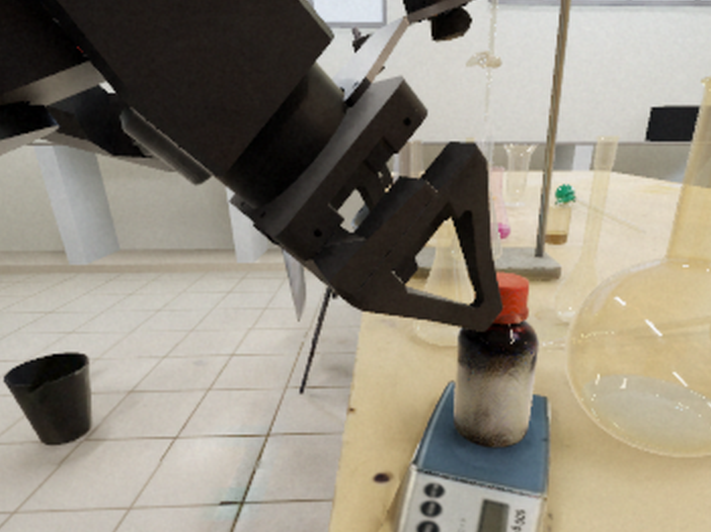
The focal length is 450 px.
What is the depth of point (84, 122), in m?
0.545
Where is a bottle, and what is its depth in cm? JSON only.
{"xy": [507, 348], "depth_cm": 23.9}
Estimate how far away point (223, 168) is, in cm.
13.4
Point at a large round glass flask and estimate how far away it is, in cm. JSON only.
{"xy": [683, 340], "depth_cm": 23.9}
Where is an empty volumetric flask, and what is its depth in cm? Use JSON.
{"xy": [582, 274], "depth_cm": 46.2}
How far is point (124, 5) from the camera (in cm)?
11.1
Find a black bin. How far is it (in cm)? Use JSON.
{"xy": [67, 417], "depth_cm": 148.3}
